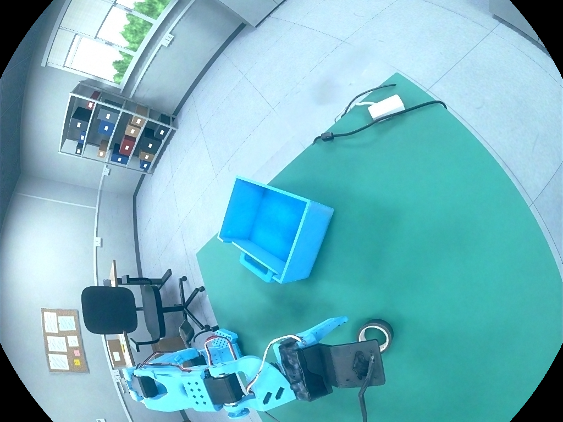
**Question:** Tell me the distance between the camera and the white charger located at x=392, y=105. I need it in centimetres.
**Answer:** The depth is 26.6 cm.

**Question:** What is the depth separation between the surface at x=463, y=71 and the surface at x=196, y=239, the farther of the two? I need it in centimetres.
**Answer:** Estimated 127.5 cm.

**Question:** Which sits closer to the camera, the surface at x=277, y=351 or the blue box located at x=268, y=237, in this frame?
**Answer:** The surface at x=277, y=351 is nearer the lens.

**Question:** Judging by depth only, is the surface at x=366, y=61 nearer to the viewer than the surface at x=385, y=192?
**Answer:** No

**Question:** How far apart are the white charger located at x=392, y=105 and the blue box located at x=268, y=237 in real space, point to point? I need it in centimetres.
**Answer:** Just about 31.3 cm.

